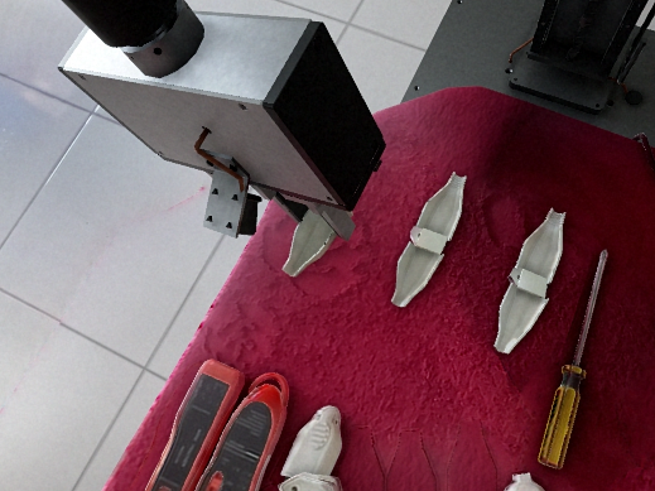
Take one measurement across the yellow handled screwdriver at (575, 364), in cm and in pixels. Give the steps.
Real size ≈ 17.7 cm
Opposite edges: (549, 466), (606, 249)
Apparent size = √((606 - 549)² + (466 - 249)²) = 224 px
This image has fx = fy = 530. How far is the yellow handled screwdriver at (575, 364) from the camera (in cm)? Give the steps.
Distance from the camera = focal length × real size / apparent size = 530 × 17.7 / 224 = 41.9 cm
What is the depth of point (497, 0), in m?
1.020
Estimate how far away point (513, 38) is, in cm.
99.4
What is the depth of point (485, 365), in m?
0.425
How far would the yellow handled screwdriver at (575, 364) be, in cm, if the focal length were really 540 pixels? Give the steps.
Distance from the camera = focal length × real size / apparent size = 540 × 17.7 / 224 = 42.7 cm
